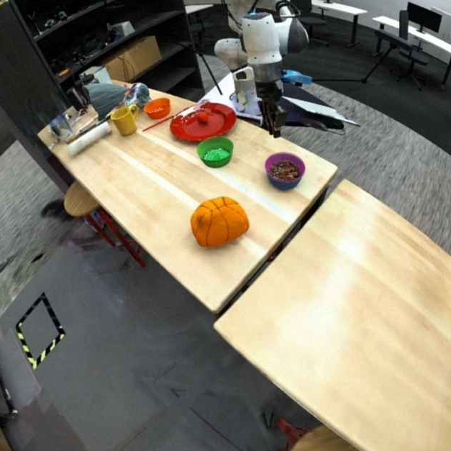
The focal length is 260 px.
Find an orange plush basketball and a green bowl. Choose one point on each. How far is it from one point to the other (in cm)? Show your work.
Orange plush basketball: at (224, 218), depth ~ 58.8 cm
Green bowl: at (209, 155), depth ~ 83.0 cm
Gap across the image ~ 25.1 cm
Depth gap = 83.0 - 58.8 = 24.2 cm
Distance = sqrt(gap across the image**2 + depth gap**2) = sqrt(25.1**2 + 24.2**2) = 34.9 cm
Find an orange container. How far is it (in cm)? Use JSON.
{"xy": [156, 109], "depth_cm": 102.1}
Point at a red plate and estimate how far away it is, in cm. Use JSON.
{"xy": [183, 129], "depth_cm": 91.4}
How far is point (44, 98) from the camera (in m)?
1.248
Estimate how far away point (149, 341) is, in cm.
153.4
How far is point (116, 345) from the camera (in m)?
1.548
